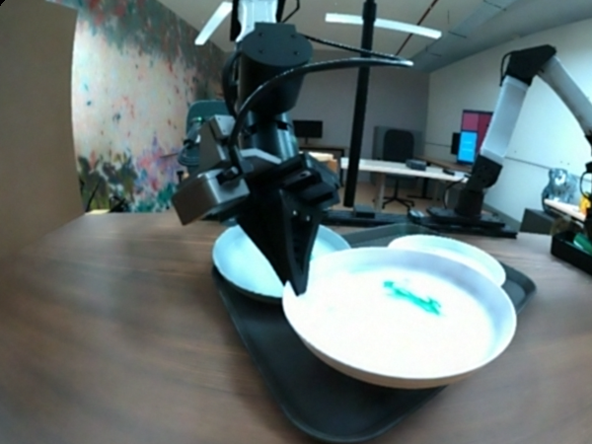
Input: I'd like to know how much farther the green sponge located at (x=588, y=247) is than the plate located at (x=354, y=303) from where the camera is. Give it in centimeters.
Output: 12.6
Input: How far does the small tray located at (x=563, y=250) lie from the point of view of this shot (centimeters)?
Output: 39.2
Input: Say the depth of point (x=65, y=303). Give it in centimeters.
Output: 26.8
Input: Point (x=308, y=166) further away than point (x=380, y=235)? (yes/no)
Output: no
Input: How far from point (x=496, y=368) is the plate located at (x=354, y=303) (centimeters)?
Output: 16.1
Input: How far is point (x=96, y=315) beyond point (x=496, y=368) as seen from the camera (centimeters)?
Output: 7.3
Input: Which is closer to where the photo was taken from, point (x=114, y=394) or point (x=413, y=281)?
Output: point (x=114, y=394)
